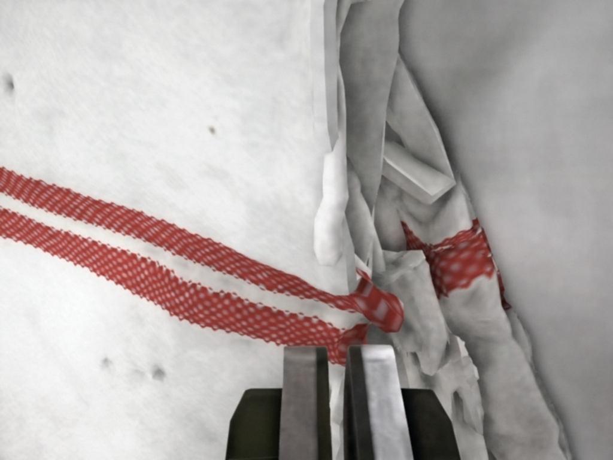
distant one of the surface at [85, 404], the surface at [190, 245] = The surface at [85, 404]
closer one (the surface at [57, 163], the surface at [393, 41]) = The surface at [393, 41]
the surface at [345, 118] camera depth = 2.9 inches
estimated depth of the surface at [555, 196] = 4.6 inches
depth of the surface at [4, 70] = 4.4 inches
